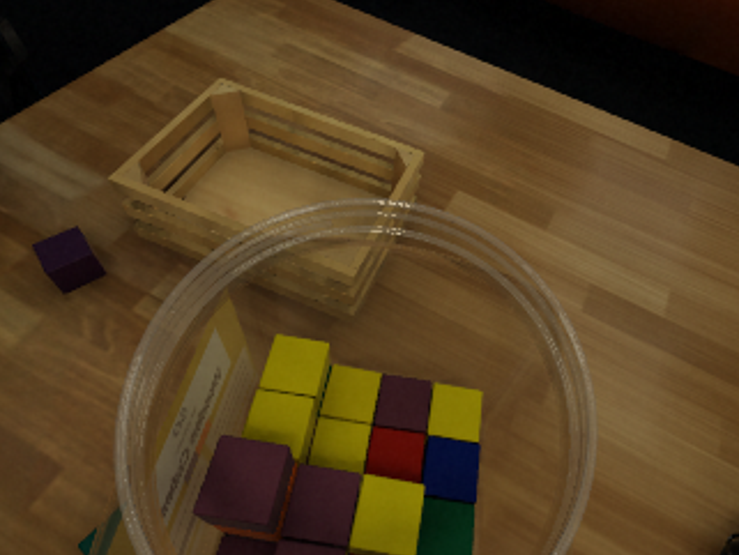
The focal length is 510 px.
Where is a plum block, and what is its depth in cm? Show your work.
Location: (231, 491)
Edge pixels: (207, 474), (287, 494)
Apparent size = √((287 - 207)² + (494 - 474)²) = 82 px
Real size ≈ 2.9 cm
Depth = focal length · real size / apparent size = 510 · 2.9 / 82 = 18.0 cm
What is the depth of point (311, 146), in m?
0.375
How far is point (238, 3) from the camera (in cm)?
52.6
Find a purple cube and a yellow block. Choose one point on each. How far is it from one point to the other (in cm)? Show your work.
Purple cube: pixel (65, 263), depth ≈ 29.7 cm
Yellow block: pixel (348, 401), depth ≈ 24.4 cm
Gap across the image ≈ 18.5 cm
Depth gap = 29.7 - 24.4 = 5.3 cm
Total distance = √(gap across the image² + depth gap²) = √(18.5² + 5.3²) = 19.2 cm
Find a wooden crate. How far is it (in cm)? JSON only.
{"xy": [272, 180], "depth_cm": 38.5}
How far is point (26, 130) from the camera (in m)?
0.386
